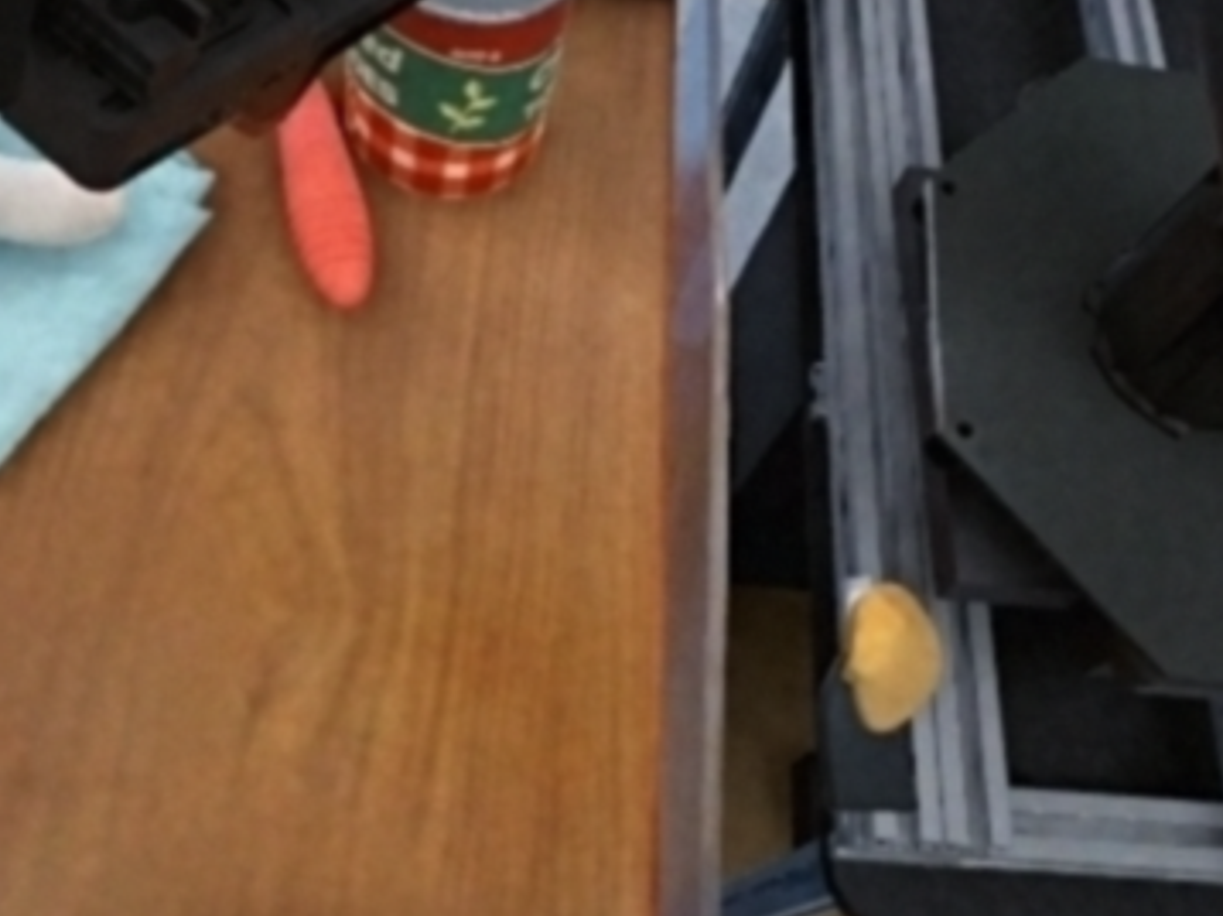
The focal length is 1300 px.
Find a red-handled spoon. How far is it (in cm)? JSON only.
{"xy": [339, 210], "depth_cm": 38.5}
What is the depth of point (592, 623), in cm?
36.0
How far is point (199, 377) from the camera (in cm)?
37.0
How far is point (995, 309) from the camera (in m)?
0.366
